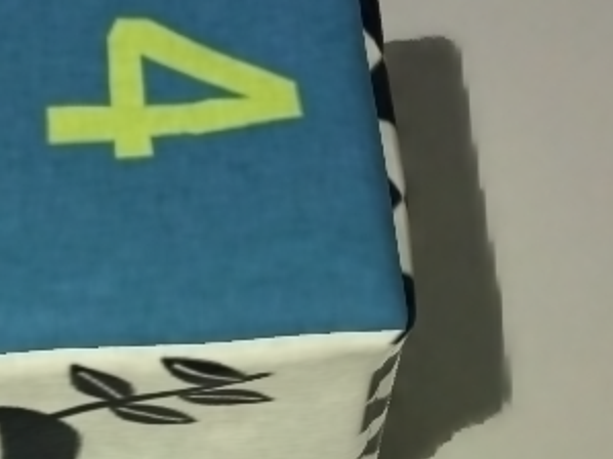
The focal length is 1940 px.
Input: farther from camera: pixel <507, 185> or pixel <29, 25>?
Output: Pixel <507, 185>
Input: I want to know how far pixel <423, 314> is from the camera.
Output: 36.5 cm
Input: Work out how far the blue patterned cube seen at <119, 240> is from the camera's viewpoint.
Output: 27.4 cm
